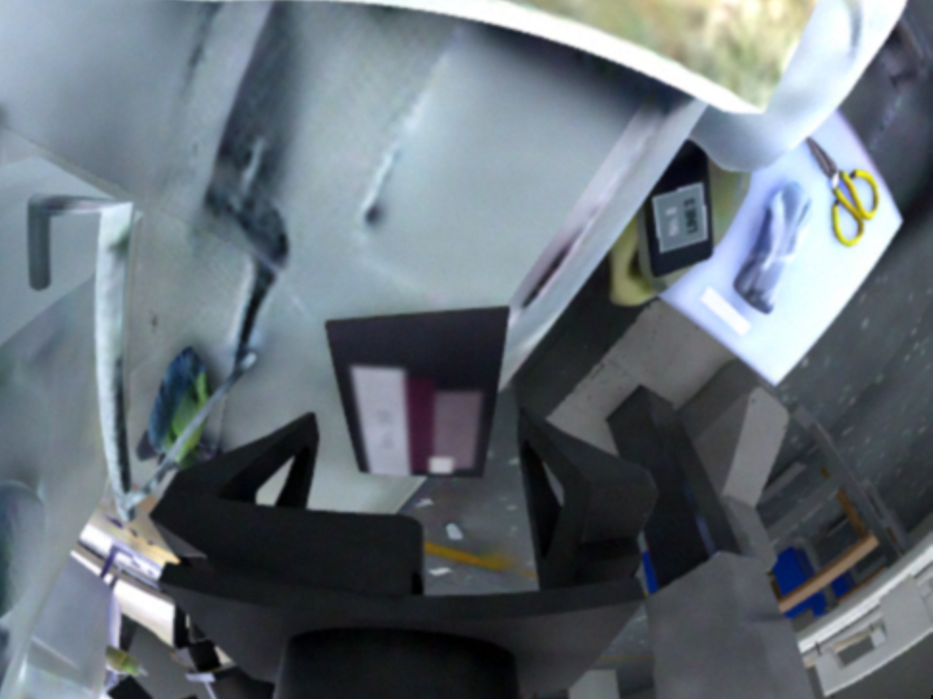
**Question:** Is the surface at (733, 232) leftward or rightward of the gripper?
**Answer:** I'm going with right.

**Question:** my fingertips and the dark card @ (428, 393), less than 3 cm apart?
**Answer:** Yes.

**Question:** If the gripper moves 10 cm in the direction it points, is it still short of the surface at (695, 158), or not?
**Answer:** Yes.

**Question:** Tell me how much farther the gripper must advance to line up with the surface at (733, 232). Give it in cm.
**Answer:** Close to 25.7 cm.

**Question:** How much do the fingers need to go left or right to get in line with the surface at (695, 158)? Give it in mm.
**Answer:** Maybe 254 mm right.

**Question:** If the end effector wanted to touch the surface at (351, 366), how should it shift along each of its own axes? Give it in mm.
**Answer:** Move the gripper 27 mm left, 21 mm up and 10 mm forward.

